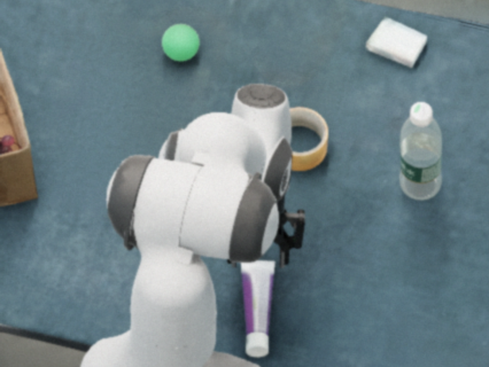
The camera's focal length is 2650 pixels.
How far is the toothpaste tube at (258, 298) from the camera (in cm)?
392.9
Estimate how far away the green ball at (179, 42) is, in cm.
422.6
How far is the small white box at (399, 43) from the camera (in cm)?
426.1
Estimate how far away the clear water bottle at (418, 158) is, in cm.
407.2
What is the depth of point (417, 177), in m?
4.052
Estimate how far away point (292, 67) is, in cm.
422.7
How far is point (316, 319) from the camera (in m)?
4.012
